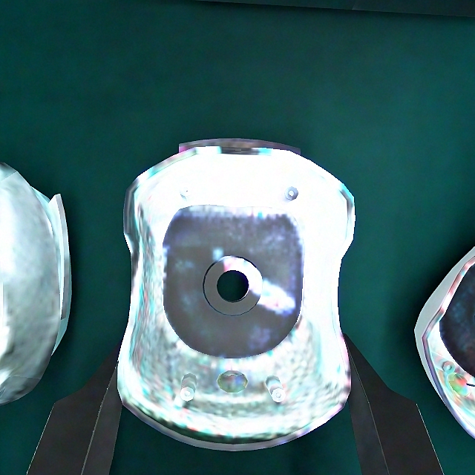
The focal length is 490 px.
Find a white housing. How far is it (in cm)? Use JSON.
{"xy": [265, 226], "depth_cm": 17.6}
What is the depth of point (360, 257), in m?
0.199
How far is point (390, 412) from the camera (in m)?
0.119
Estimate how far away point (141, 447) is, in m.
0.197
